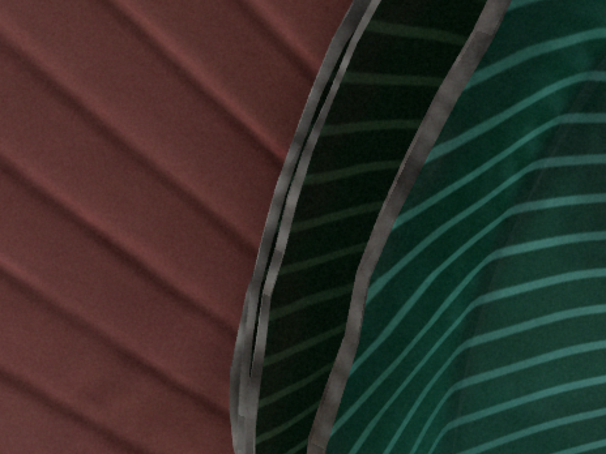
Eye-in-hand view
What's the distance from my viewpoint to the spot at pixel (571, 178)? Round it. Write numbers in words.
eleven centimetres
What's the distance from my viewpoint to the spot at pixel (550, 105)? Round it. Write numbers in words.
ten centimetres
What's the distance from my viewpoint to the spot at pixel (384, 189)? Round it. Write numbers in words.
eleven centimetres
